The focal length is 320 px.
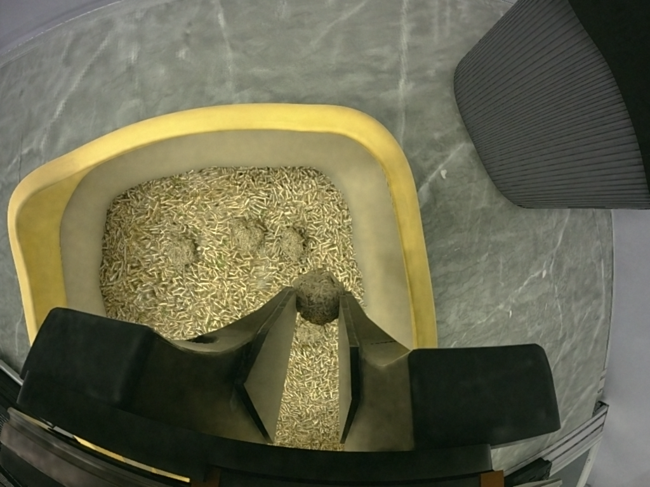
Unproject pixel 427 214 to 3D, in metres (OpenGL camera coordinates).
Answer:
(0.104, 0.030, -0.307)

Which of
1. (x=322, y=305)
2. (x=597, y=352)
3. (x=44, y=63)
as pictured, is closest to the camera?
(x=322, y=305)

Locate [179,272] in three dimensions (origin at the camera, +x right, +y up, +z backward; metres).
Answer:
(-0.123, -0.025, -0.248)

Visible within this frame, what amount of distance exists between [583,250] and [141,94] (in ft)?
1.931

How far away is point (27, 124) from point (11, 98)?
0.220ft

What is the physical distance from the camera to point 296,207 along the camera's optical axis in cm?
28.0

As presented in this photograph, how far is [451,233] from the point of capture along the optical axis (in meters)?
0.312

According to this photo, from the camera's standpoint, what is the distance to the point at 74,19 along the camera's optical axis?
23.9 cm

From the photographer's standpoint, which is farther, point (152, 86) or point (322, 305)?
point (152, 86)

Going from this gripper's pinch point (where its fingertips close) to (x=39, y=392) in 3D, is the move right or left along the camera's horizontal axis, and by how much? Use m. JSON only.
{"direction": "left", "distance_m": 0.032}

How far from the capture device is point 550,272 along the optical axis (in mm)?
337

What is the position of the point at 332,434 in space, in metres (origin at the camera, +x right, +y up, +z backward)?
(0.008, -0.204, -0.295)

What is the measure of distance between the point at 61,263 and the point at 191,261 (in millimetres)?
111

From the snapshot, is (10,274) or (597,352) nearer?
(10,274)

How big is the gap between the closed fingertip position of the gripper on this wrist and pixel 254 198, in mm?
151

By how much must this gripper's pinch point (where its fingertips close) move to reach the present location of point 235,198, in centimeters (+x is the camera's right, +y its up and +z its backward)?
(-7.4, 5.7, -11.9)

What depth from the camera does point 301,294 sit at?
13.5 centimetres

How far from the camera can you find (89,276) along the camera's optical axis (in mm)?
215

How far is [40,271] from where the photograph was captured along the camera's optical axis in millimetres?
141

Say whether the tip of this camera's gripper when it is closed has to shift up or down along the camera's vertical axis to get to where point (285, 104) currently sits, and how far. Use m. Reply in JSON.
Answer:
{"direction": "up", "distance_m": 0.087}

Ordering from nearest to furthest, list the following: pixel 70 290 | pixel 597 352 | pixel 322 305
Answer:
pixel 322 305 → pixel 70 290 → pixel 597 352

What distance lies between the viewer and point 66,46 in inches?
9.46

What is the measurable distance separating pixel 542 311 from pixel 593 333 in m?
0.155

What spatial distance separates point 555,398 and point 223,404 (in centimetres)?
6.0

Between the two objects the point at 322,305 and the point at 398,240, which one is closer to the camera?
the point at 322,305

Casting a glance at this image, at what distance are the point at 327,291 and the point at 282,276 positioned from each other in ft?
0.496

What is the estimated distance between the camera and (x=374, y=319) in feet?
0.927
